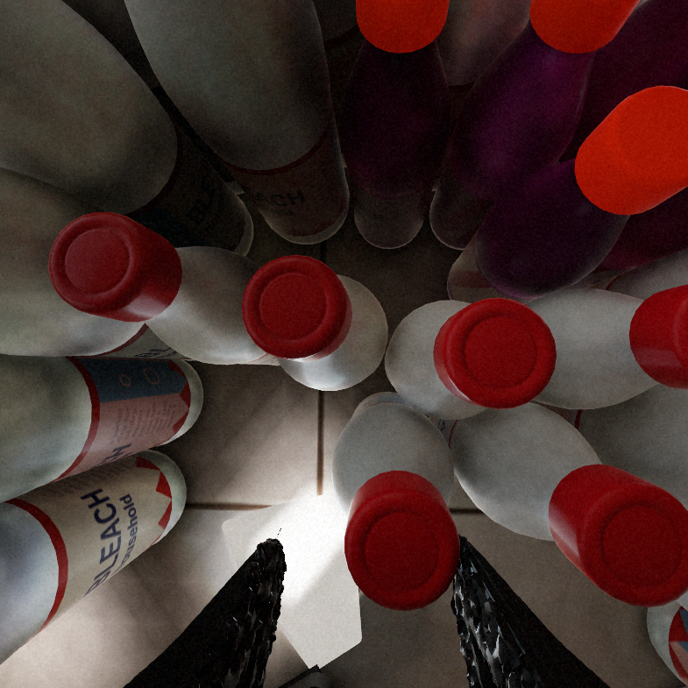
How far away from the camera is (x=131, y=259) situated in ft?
0.298

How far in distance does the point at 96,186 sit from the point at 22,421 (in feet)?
0.317

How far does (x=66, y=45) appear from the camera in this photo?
0.114 metres

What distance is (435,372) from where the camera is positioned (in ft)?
0.344

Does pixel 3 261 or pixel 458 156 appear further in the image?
pixel 458 156

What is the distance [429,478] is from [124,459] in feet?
0.716

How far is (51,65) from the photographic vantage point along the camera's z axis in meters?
0.112

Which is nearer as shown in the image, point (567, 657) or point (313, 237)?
point (567, 657)

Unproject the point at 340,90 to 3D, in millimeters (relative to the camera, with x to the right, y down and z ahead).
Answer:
(0, -147, 187)

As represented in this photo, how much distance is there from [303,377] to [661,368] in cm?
11.2

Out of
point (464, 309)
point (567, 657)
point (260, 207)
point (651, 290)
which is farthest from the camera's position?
point (260, 207)

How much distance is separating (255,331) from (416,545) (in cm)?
6.6

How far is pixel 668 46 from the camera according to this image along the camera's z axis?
109mm

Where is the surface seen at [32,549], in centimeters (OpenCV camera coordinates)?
(-13.1, 8.7, 15.1)

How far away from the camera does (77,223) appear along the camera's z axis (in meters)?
0.093

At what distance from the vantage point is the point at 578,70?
10.7cm

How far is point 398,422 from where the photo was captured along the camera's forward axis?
128mm

